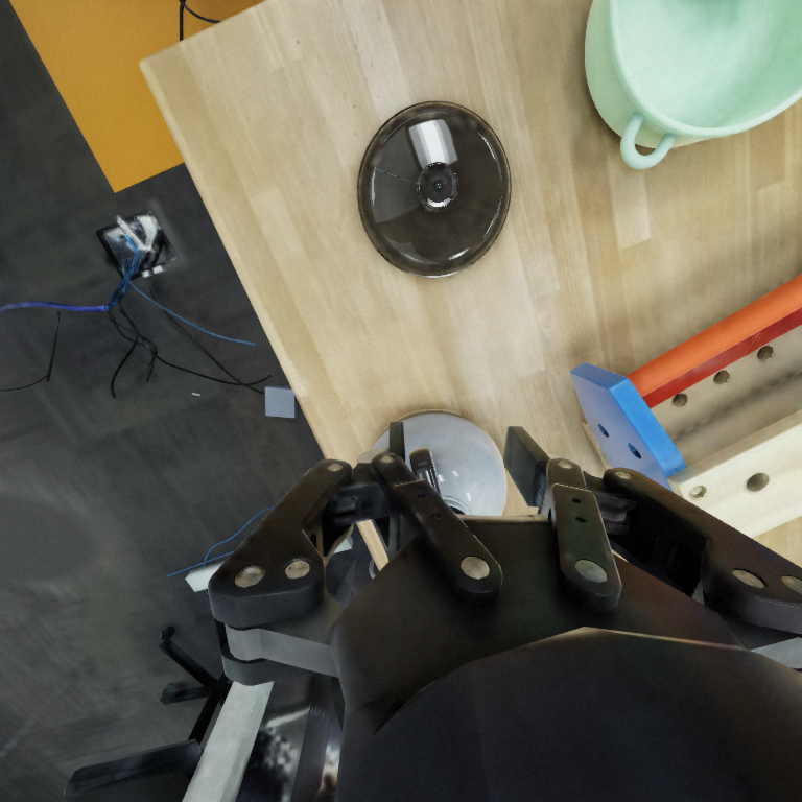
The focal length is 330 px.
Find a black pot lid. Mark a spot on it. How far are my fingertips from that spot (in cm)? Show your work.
Where the fingertips would meet: pixel (453, 439), depth ≈ 17.3 cm
Black pot lid: pixel (452, 155), depth ≈ 24.8 cm
Forward = object depth − fingertip depth = 24.8 − 17.3 = 7.5 cm
Right of the fingertips ≈ 1.1 cm
Down from the fingertips ≈ -20.4 cm
Total distance = √(forward² + right² + down²) = √(7.5² + 1.1² + (-20.4)²) = 21.8 cm
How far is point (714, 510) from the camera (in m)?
0.224
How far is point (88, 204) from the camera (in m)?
0.938
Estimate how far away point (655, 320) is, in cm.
30.3
